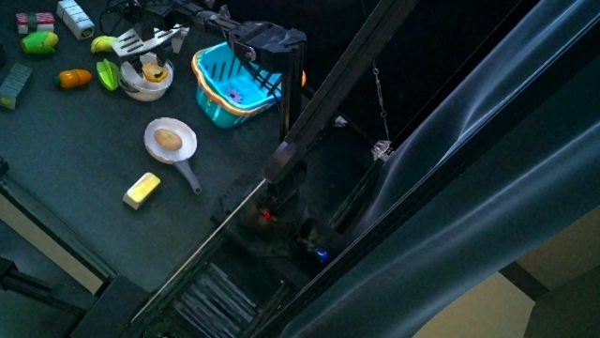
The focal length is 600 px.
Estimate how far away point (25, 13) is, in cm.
133.4
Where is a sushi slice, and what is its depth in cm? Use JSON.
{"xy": [10, 84], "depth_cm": 121.6}
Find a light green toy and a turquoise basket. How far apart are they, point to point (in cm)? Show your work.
Light green toy: pixel (110, 79), depth ≈ 133.5 cm
Turquoise basket: pixel (209, 86), depth ≈ 134.0 cm
Difference in the image plane ≈ 22.2 cm
Depth difference = 134.0 - 133.5 = 0.5 cm
Distance = √(difference in the image plane² + depth difference²) = √(22.2² + 0.5²) = 22.2 cm
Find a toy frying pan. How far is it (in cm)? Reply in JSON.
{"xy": [181, 165], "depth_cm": 129.8}
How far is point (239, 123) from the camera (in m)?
1.47
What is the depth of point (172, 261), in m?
1.20
